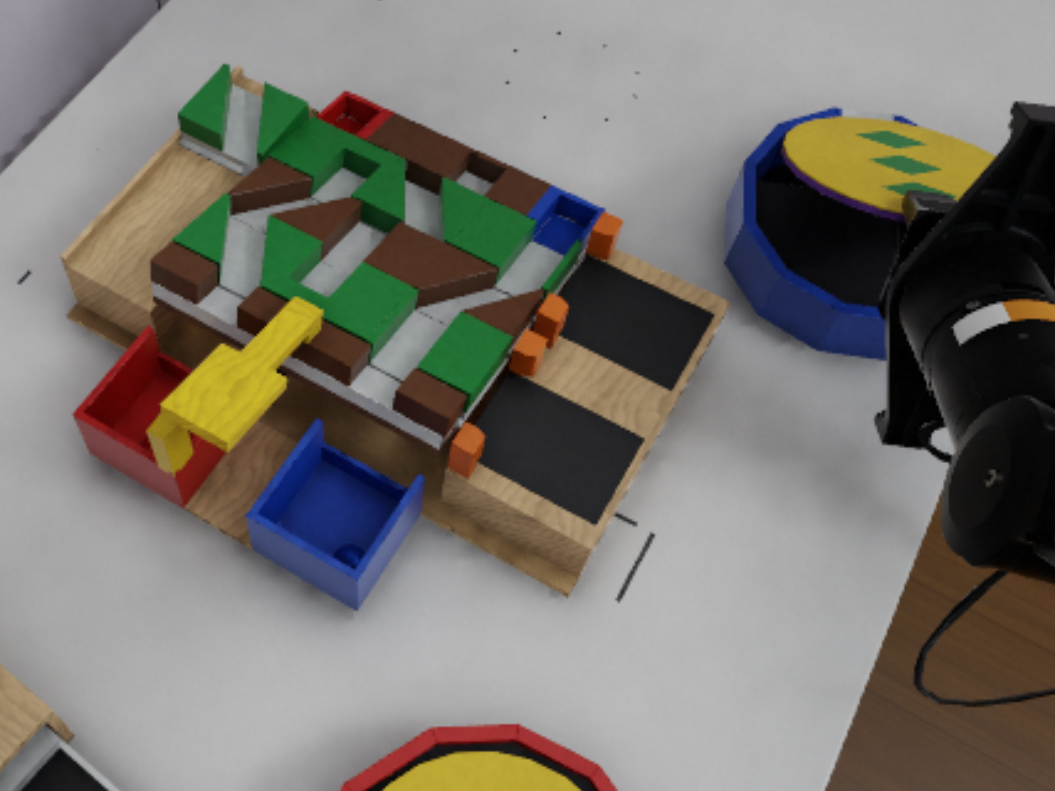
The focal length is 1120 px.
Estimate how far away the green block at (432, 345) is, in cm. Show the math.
Physical size ≈ 6.1 cm
Edges: (388, 314), (489, 385)
Apparent size = sqrt((489 - 388)^2 + (385 - 314)^2) = 123 px
Depth = focal length * physical size / apparent size = 1120 * 6.1 / 123 = 55.5 cm
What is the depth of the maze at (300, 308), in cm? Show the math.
Physical size ≈ 32.3 cm
Edges: (109, 202), (627, 491)
Apparent size = sqrt((627 - 109)^2 + (491 - 202)^2) = 593 px
Depth = focal length * physical size / apparent size = 1120 * 32.3 / 593 = 61.0 cm
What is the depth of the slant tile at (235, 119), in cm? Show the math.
Physical size ≈ 5.9 cm
Edges: (193, 98), (282, 143)
Apparent size = sqrt((282 - 193)^2 + (143 - 98)^2) = 100 px
Depth = focal length * physical size / apparent size = 1120 * 5.9 / 100 = 66.1 cm
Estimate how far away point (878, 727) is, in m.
1.275
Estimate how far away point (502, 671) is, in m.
0.546
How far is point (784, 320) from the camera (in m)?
0.633
